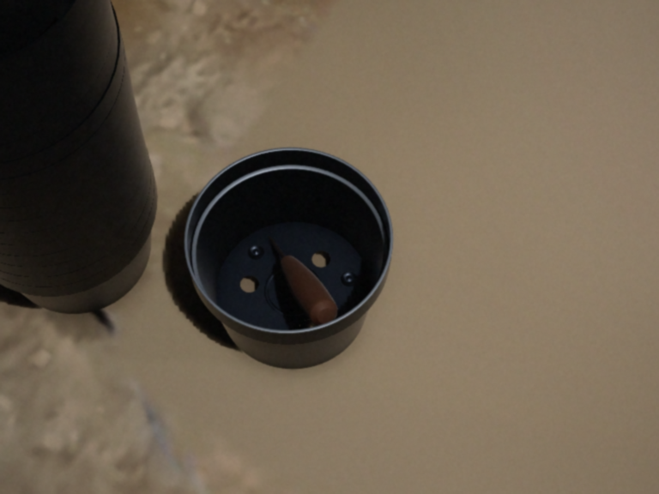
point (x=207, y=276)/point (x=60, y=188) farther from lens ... point (x=207, y=276)
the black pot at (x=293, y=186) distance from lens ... 36.2 inches
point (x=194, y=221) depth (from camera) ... 34.5 inches
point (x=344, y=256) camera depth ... 37.2 inches
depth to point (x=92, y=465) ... 35.1 inches
